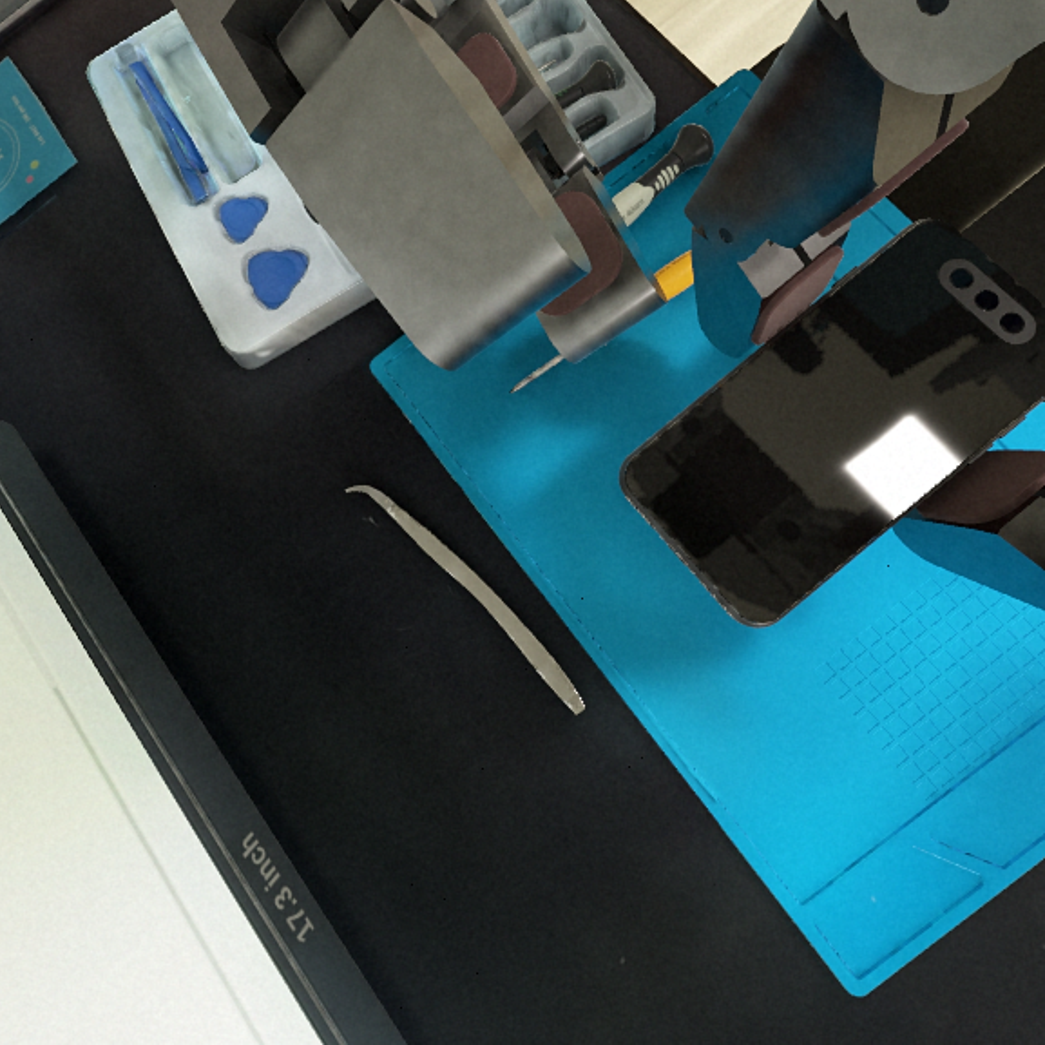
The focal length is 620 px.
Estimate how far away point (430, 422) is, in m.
0.288
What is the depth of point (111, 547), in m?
0.302
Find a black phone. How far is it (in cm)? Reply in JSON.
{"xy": [823, 493], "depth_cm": 19.0}
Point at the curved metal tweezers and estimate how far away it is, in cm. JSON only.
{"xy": [564, 692], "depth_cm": 26.3}
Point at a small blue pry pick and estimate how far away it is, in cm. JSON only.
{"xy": [236, 212], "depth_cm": 30.0}
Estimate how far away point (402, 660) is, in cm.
27.6
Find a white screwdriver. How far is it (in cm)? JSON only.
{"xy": [690, 154], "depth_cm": 27.6}
